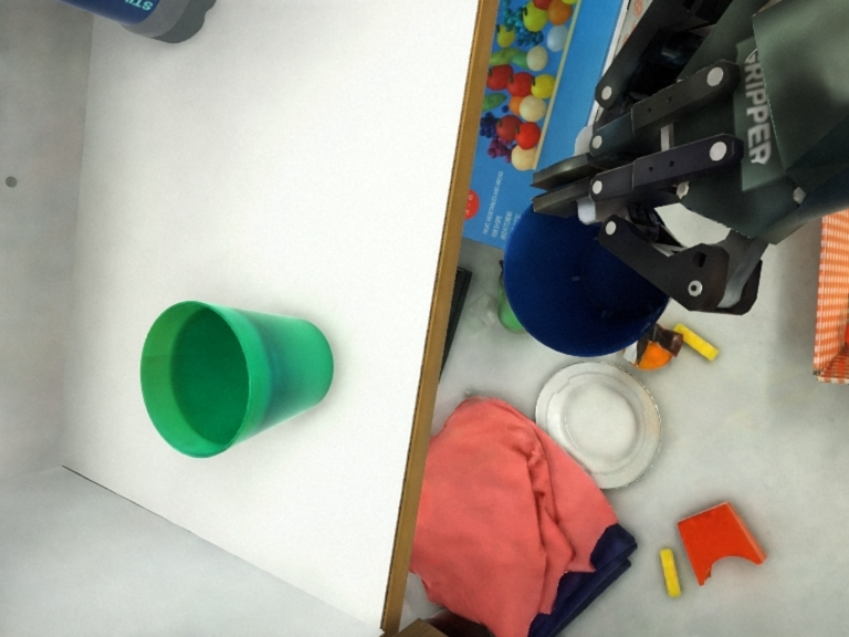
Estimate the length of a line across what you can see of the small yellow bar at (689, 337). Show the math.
Actual size ≈ 5.2 cm
Opposite edges: (675, 327), (715, 356)
Apparent size = √((715 - 675)² + (356 - 327)²) = 49 px
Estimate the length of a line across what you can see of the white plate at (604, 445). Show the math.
Actual size ≈ 15.3 cm
Opposite edges: (556, 371), (650, 466)
Apparent size = √((650 - 556)² + (466 - 371)²) = 134 px
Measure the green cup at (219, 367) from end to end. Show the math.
Actual size ≈ 9.7 cm
Opposite edges: (144, 405), (310, 322)
Apparent size = √((310 - 144)² + (405 - 322)²) = 186 px
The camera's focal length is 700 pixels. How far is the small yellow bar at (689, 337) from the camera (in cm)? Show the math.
Distance = focal length · actual size / apparent size = 700 · 5.2 / 49 = 74.3 cm
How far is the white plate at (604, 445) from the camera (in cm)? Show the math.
Distance = focal length · actual size / apparent size = 700 · 15.3 / 134 = 79.9 cm
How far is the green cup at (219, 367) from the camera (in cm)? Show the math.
Distance = focal length · actual size / apparent size = 700 · 9.7 / 186 = 36.5 cm
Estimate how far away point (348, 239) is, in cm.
39.3
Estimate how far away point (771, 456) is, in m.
0.754
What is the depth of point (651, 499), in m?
0.822
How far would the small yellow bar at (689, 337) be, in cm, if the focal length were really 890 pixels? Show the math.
Distance = focal length · actual size / apparent size = 890 · 5.2 / 49 = 94.4 cm
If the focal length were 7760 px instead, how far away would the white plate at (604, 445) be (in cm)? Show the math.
Distance = focal length · actual size / apparent size = 7760 · 15.3 / 134 = 886.0 cm
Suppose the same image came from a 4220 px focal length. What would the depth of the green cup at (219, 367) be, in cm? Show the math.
Distance = focal length · actual size / apparent size = 4220 · 9.7 / 186 = 220.1 cm
